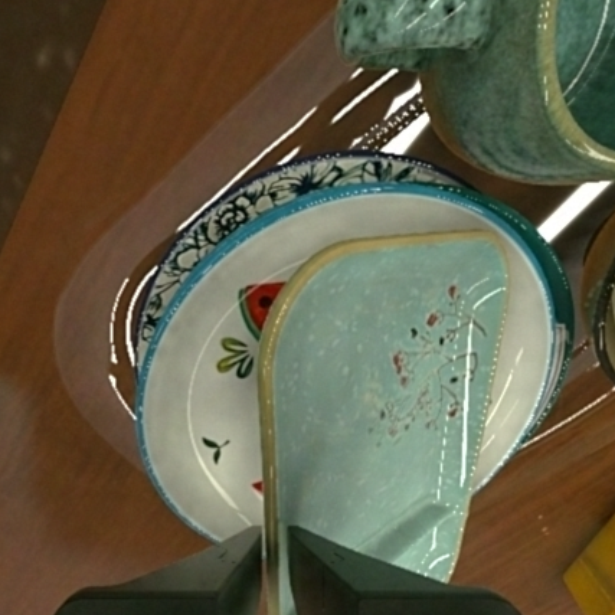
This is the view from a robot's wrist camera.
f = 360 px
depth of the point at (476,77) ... 13 centimeters
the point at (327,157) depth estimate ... 16 centimeters
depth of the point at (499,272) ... 17 centimeters
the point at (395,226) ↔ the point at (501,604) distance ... 13 centimeters
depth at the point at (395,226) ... 16 centimeters
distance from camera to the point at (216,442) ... 17 centimeters
